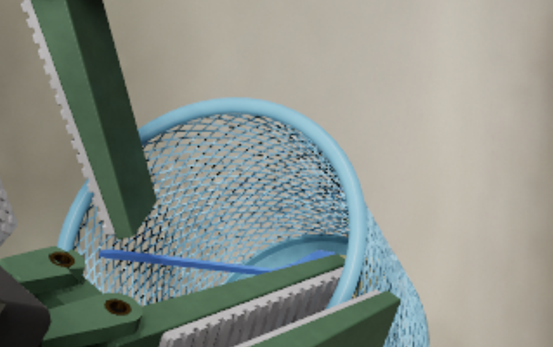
**Question:** For pixel (279,21) and pixel (54,0), how much farther from the camera is the first, in meters? Round it.
**Answer:** Approx. 0.27 meters

**Question:** Depth of pixel (311,129) from the viewer, in meters? Round it.
**Answer:** Approx. 0.34 meters

**Question:** Are the camera and pixel (444,132) separated by more than 1 meter? Answer yes or no.
**Answer:** No

**Question:** As seen in the photo, which lies farther from the camera: pixel (392,264) or pixel (550,307)?
**Answer:** Pixel (550,307)

**Question:** If I'm looking through this camera, how far away is pixel (37,335), in meters? Round it.
**Answer:** Approx. 0.21 meters

